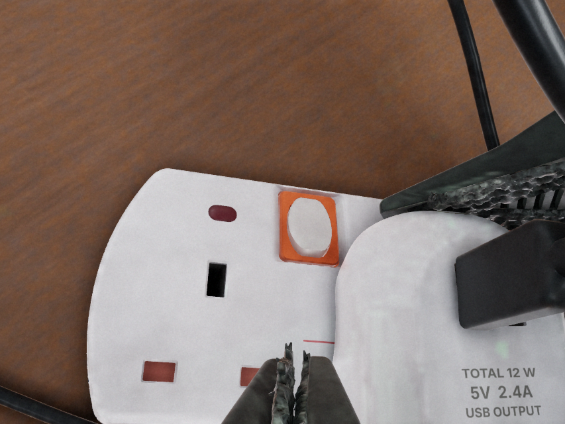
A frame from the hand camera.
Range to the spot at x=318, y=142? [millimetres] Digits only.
196

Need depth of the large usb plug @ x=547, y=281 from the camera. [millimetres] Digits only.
95

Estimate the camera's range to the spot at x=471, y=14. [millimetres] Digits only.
231

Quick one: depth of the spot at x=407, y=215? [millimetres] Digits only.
141

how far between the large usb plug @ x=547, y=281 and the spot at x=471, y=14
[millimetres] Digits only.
165

